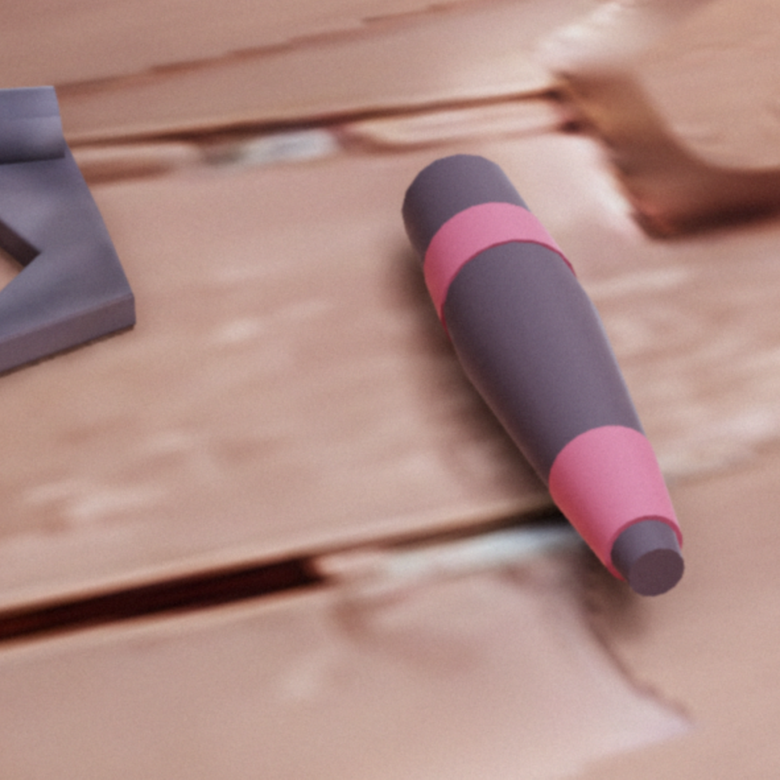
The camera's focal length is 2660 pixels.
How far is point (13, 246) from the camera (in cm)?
53.9
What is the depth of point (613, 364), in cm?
48.7
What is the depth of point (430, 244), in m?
0.53
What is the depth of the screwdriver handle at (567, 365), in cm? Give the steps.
Actual size: about 2.5 cm
Edges: (492, 410), (609, 342)
Apparent size = sqrt((609 - 492)^2 + (410 - 342)^2) = 135 px
Distance from the camera = focal length * actual size / apparent size = 2660 * 2.5 / 135 = 49.3 cm
